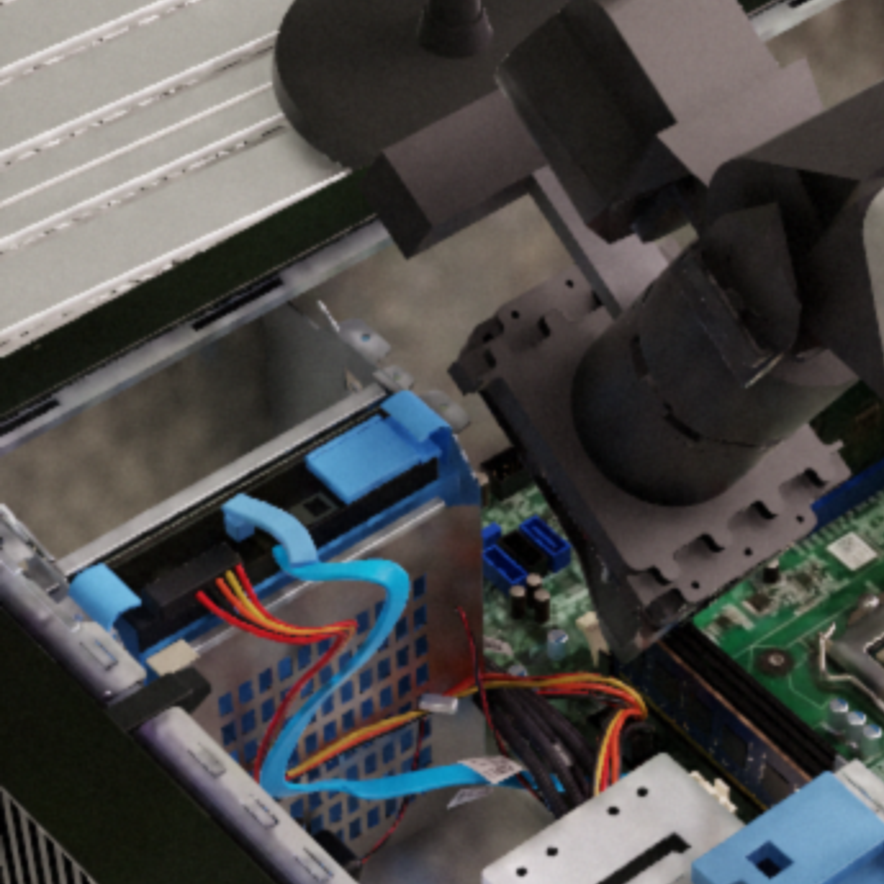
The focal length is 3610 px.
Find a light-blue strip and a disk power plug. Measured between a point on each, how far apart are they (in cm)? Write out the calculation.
Light-blue strip: pixel (299, 553), depth ≈ 95.4 cm
Disk power plug: pixel (176, 587), depth ≈ 95.8 cm
Offset across the image ≈ 3.4 cm
Depth offset = 95.8 - 95.4 = 0.4 cm
Total distance = √(offset across the image² + depth offset²) = √(3.4² + 0.4²) = 3.4 cm
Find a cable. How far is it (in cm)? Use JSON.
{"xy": [240, 618], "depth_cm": 95.5}
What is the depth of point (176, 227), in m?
1.289
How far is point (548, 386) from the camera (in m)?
1.018
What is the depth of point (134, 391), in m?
1.041
